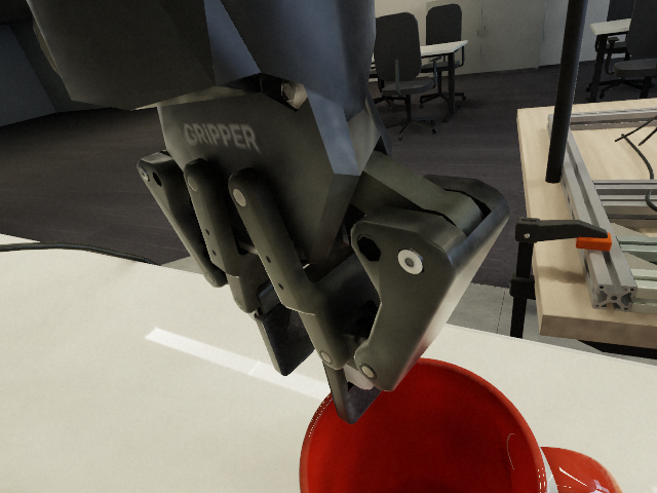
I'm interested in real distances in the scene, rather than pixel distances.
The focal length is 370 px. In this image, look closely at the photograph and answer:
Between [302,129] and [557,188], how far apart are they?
2.475 ft

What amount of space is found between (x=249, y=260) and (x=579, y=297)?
0.459m

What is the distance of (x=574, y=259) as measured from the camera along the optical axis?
49.9 centimetres

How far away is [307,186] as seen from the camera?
3.29 inches

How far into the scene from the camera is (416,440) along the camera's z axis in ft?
0.636

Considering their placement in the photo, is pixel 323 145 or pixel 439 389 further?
pixel 439 389

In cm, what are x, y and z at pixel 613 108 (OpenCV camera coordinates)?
(82.2, -39.9, 101.4)

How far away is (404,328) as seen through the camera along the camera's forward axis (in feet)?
0.261

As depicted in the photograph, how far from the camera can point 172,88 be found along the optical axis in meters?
0.068

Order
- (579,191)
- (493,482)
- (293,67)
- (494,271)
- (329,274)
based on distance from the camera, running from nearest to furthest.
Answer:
(293,67) → (329,274) → (493,482) → (579,191) → (494,271)

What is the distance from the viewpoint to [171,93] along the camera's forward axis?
68mm

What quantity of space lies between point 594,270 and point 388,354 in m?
0.447

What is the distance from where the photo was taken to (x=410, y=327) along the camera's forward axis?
0.078 metres

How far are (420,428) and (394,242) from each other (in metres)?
0.159

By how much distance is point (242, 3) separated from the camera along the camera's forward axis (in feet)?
0.201

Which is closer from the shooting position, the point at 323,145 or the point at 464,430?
the point at 323,145

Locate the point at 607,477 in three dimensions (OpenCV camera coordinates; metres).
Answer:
(0.104, 0.086, 0.132)
